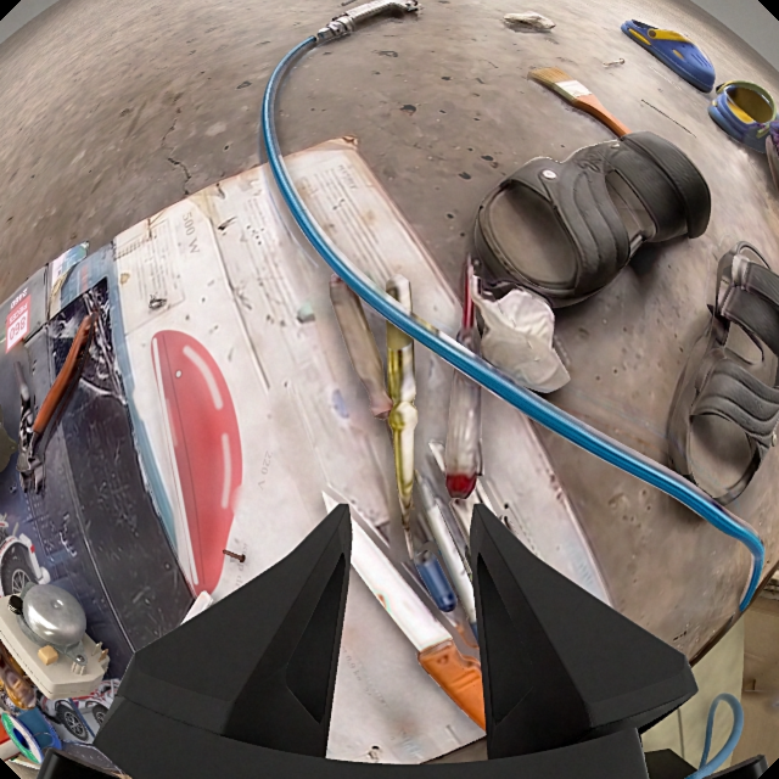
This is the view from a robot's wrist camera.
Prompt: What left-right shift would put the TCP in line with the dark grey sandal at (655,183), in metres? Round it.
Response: right 0.14 metres

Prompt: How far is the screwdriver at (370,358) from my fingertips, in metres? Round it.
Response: 0.09 metres

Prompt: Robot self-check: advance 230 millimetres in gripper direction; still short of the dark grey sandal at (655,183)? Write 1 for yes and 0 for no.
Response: 0

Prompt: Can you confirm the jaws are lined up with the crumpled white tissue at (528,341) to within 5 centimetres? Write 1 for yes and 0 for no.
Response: 0

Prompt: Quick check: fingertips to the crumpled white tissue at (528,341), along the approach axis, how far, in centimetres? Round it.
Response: 9 centimetres

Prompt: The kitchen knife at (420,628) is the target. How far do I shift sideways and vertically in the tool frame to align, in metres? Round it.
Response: right 0.01 metres, then down 0.09 metres

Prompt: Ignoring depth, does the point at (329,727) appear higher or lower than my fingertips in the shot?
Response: lower

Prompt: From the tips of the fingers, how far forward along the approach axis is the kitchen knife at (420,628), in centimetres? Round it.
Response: 1 centimetre

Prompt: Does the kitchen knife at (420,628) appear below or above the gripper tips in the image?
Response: below

